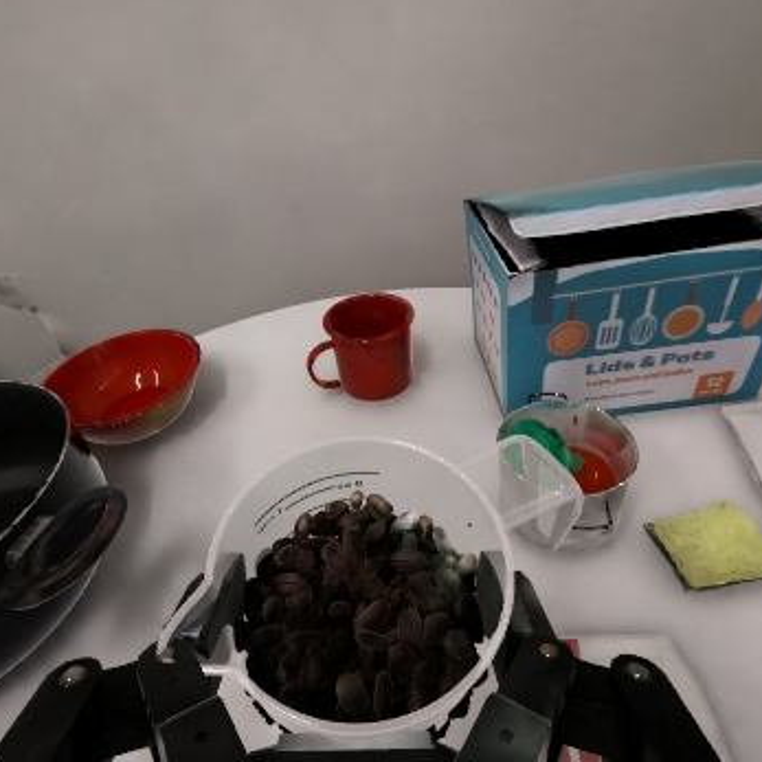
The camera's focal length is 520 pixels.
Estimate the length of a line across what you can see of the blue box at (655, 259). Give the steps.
True size: about 20.7 cm
Edge pixels: (644, 171), (674, 408)
Size in pixels = sqrt((674 - 644)^2 + (408 - 171)^2) = 239 px
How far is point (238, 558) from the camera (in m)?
0.157
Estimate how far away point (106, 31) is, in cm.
69.3
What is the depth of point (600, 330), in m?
0.412
